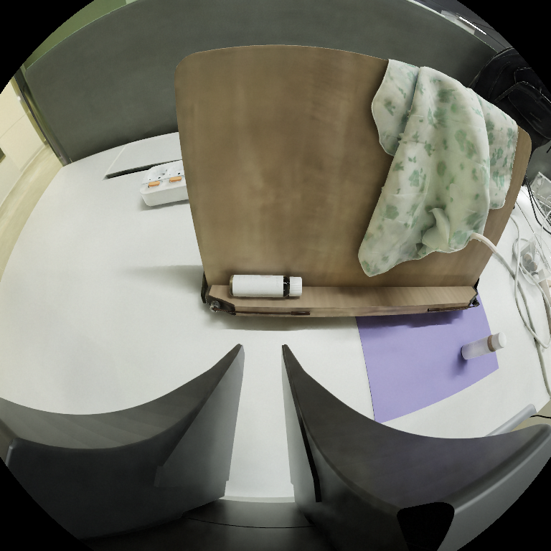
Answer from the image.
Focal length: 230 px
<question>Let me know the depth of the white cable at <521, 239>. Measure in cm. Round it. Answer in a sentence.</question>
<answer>The z-distance from the camera to the white cable at <521, 239> is 35 centimeters.</answer>
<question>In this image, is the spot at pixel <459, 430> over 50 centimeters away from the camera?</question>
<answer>No.</answer>
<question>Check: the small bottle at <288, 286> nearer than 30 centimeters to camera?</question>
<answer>Yes.</answer>
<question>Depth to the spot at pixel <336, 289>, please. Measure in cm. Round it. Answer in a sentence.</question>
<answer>The spot at pixel <336, 289> is at a depth of 26 centimeters.</answer>
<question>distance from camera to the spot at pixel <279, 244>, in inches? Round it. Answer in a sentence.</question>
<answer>The range from the camera to the spot at pixel <279, 244> is 9 inches.</answer>
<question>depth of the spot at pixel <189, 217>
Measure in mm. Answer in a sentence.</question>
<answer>The range from the camera to the spot at pixel <189, 217> is 348 millimeters.</answer>
